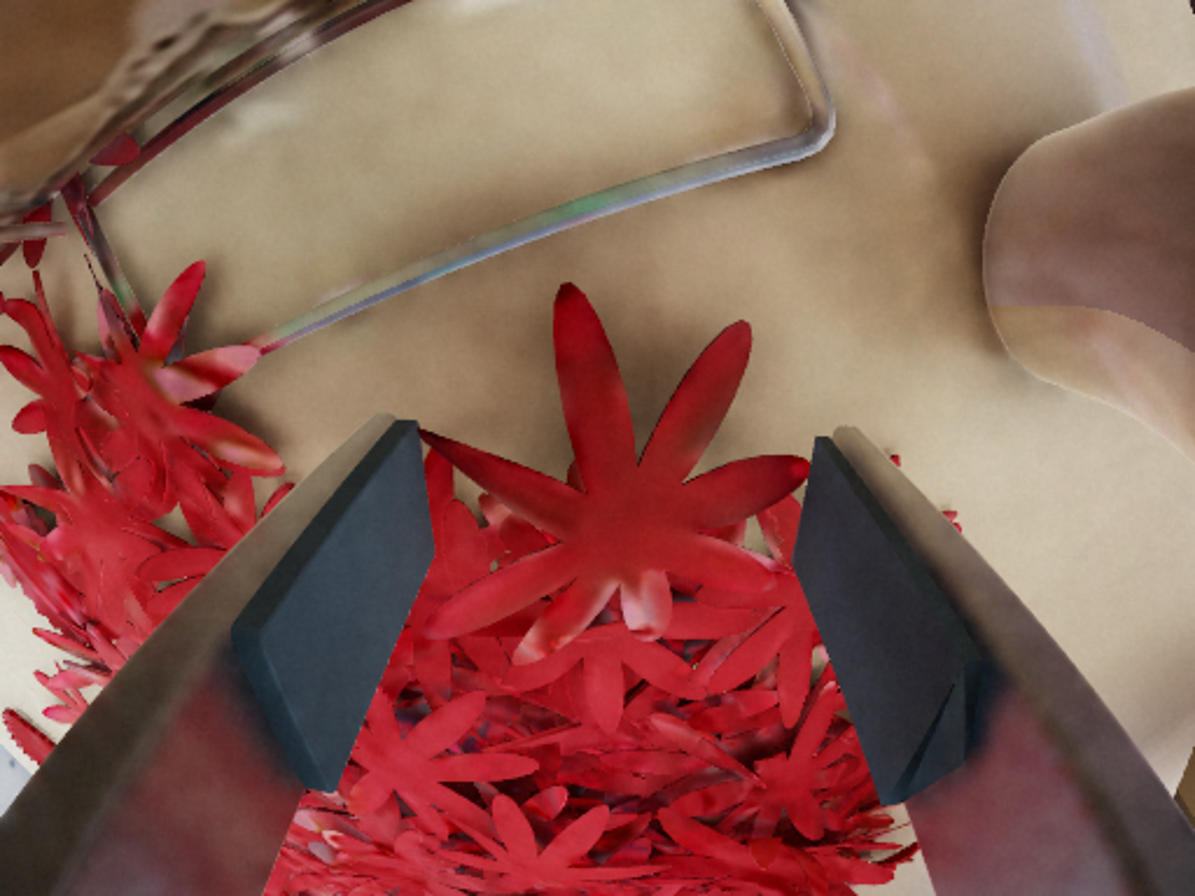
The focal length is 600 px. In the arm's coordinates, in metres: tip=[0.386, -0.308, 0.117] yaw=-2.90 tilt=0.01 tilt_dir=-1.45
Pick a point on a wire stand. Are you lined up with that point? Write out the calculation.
Wire stand: at (360, 299)
Spot straight below the gripper: (614, 419)
Error right in the image ~ -0.044 m
Error up in the image ~ 0.022 m
Image right, in the arm's axes = (cos(yaw), sin(yaw)) = (cos(-2.90), sin(-2.90)) = (-0.971, -0.239)
Image up, in the arm's axes = (-sin(yaw), cos(yaw)) = (0.239, -0.971)
Move = error right * image right + error up * image up = -0.044 * (-0.971, -0.239) + 0.022 * (0.239, -0.971) = (0.048, -0.011) m
New position = tip + move = (0.386, -0.308) + (0.048, -0.011) = (0.434, -0.319) m
Distance to move = sqrt(0.048**2 + (-0.011)**2) = 0.049 m
Lined up (within 0.02 m)? 0.049 >= 0.02, so no
